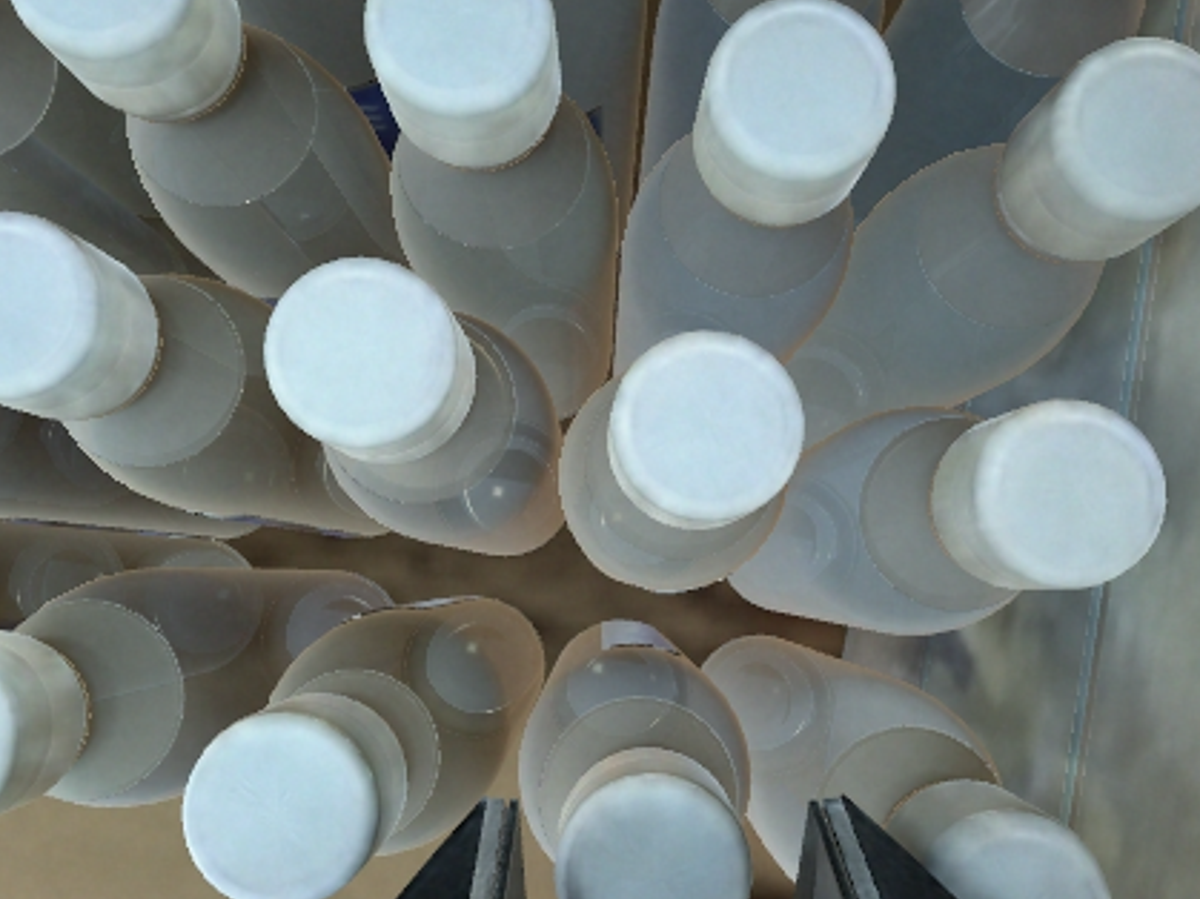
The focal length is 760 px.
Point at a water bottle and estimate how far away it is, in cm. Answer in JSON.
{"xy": [786, 67], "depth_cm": 12.5}
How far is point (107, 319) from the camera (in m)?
0.127
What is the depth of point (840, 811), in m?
0.114
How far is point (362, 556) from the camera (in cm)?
32.6
